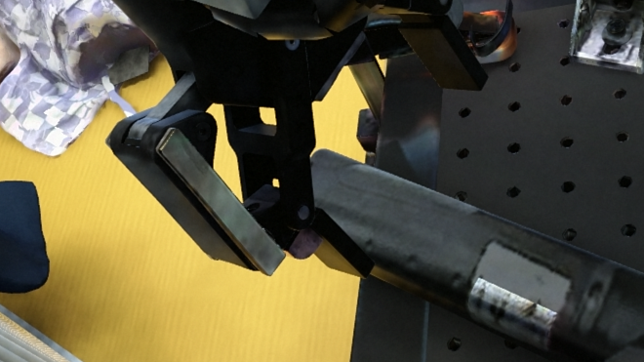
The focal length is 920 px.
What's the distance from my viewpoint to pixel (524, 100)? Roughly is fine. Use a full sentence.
The camera is separated from pixel (524, 100) by 46 centimetres.
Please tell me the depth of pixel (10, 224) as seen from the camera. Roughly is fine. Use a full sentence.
Measured from the camera, pixel (10, 224) is 56 centimetres away.
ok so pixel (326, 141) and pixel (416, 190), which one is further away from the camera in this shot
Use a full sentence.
Checking pixel (326, 141) against pixel (416, 190), the farther from the camera turns out to be pixel (326, 141).
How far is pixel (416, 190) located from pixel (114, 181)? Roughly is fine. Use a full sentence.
Going straight from pixel (416, 190) to pixel (114, 181) covers 33 centimetres.
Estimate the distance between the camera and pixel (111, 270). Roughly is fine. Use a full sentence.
The estimated depth of pixel (111, 270) from the camera is 64 centimetres.
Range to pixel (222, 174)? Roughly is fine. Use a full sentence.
The image puts pixel (222, 174) at a depth of 65 centimetres.
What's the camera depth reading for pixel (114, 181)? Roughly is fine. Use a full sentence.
The scene depth at pixel (114, 181) is 69 centimetres.
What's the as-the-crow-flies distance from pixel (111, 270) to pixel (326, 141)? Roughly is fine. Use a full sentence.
The distance from pixel (111, 270) to pixel (326, 141) is 17 centimetres.
